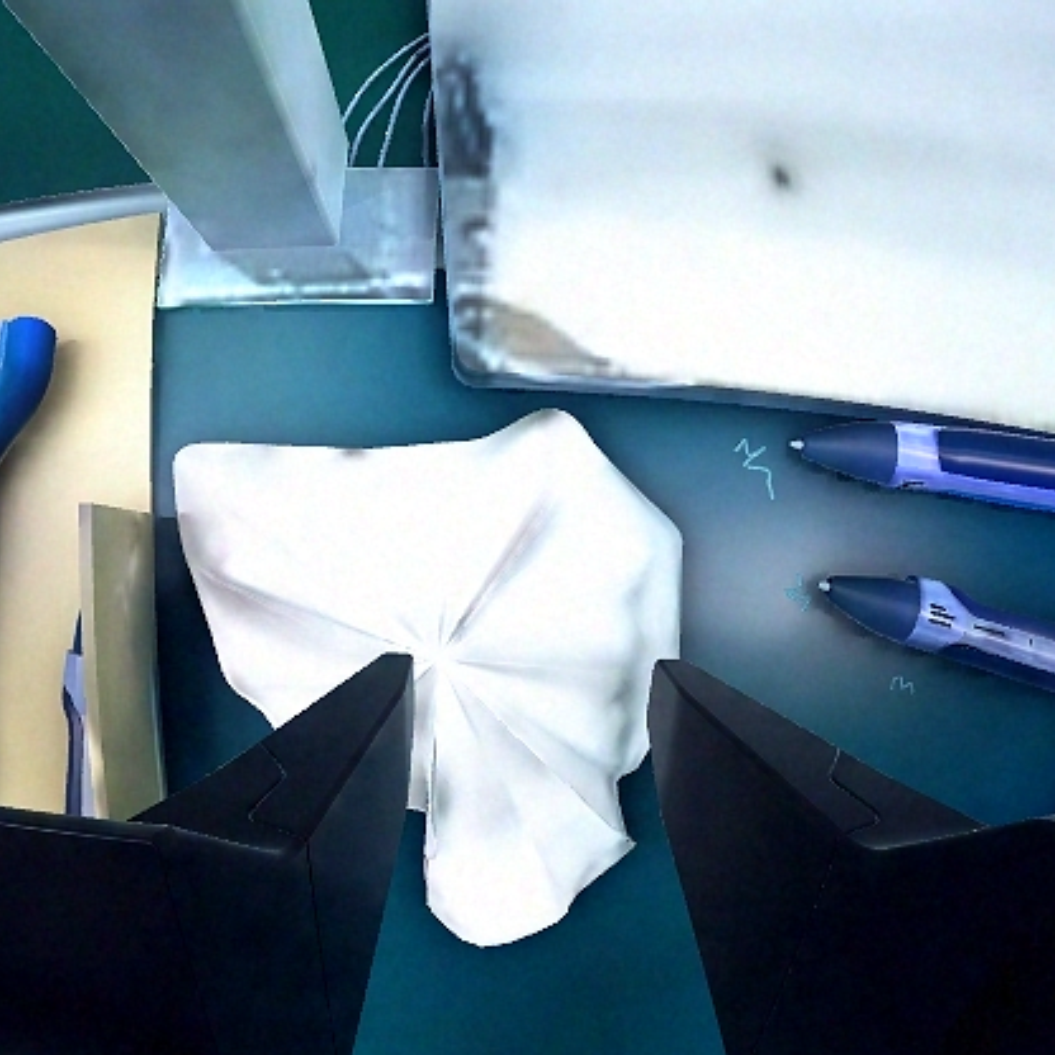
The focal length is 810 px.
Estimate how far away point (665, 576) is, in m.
0.227
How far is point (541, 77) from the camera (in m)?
0.214
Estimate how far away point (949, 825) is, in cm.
5.9
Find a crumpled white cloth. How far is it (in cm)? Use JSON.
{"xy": [549, 559], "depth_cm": 20.7}
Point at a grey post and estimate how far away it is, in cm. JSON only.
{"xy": [257, 183], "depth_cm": 18.3}
